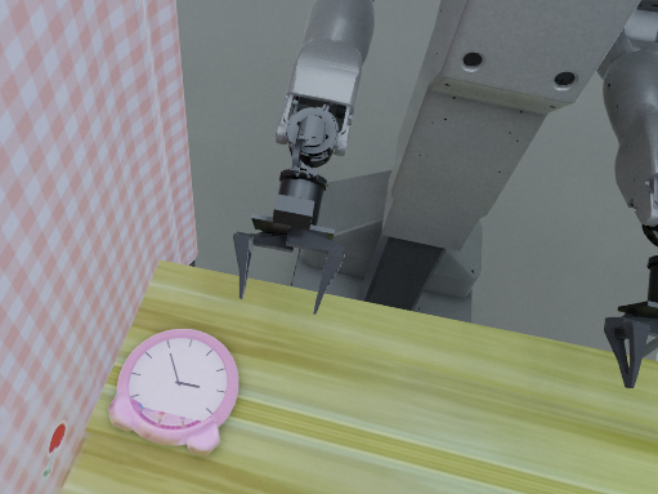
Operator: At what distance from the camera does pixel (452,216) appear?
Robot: Around 113.6 cm
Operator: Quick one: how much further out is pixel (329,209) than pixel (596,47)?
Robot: Around 90.6 cm
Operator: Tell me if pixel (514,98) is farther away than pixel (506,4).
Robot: Yes
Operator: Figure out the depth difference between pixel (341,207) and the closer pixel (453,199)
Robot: Around 52.7 cm
